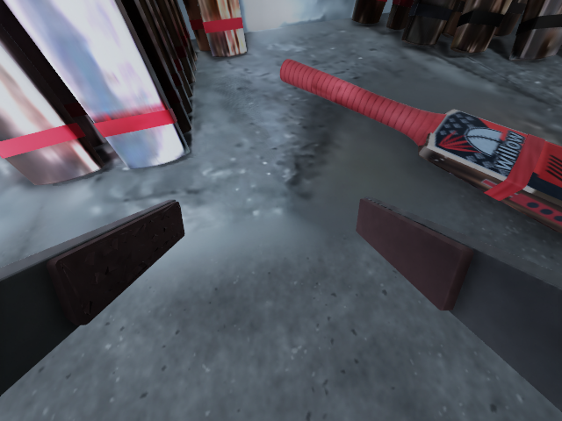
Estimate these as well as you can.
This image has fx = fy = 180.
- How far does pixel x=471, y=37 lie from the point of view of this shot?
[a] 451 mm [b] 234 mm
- a
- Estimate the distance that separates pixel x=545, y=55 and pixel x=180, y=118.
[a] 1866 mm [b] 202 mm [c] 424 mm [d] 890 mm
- d
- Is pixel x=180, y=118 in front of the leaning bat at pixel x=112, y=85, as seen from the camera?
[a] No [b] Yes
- a
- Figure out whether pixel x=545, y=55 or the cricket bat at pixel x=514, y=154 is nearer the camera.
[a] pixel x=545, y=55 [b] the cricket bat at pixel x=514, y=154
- b
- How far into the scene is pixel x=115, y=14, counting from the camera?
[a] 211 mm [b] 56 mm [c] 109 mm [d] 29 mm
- a
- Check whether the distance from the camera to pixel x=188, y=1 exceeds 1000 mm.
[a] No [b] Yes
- a
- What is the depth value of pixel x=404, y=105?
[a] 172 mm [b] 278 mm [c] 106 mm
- b
